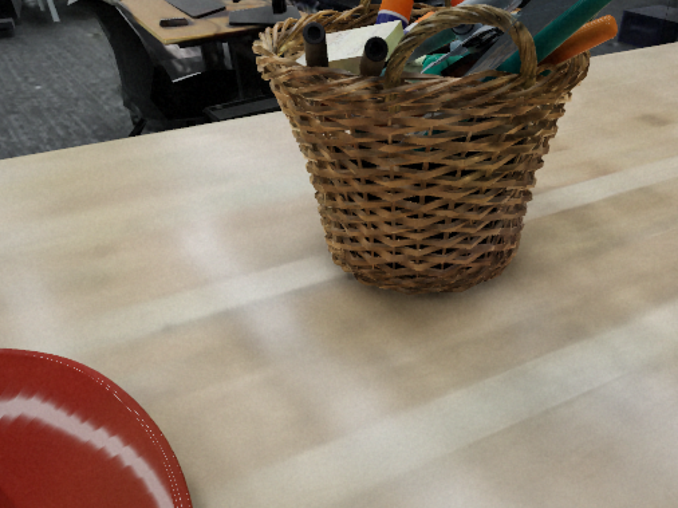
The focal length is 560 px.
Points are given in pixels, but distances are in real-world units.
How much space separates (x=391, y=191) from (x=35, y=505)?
0.183 m

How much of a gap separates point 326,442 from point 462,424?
0.057 m

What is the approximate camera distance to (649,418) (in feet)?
0.710

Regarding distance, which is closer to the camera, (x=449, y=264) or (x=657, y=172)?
(x=449, y=264)

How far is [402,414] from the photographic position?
0.755ft

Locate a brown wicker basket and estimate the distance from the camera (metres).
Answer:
(492,146), 0.239 metres

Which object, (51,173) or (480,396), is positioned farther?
(51,173)

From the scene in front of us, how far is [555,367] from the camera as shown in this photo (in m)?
0.245

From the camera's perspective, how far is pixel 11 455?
21.1 cm

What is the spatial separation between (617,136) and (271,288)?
336 millimetres

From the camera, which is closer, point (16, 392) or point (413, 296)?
point (16, 392)

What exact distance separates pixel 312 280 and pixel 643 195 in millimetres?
242

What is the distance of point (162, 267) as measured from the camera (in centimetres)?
33.9

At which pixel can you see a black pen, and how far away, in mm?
[320,59], 221 mm

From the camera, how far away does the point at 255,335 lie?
0.281 metres

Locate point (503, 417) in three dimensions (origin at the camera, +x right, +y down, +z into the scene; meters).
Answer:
(0.069, 0.069, 0.224)

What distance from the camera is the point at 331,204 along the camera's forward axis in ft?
0.960

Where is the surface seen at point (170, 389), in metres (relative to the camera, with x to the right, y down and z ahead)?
(-0.074, 0.061, 0.255)

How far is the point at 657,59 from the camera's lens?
647mm
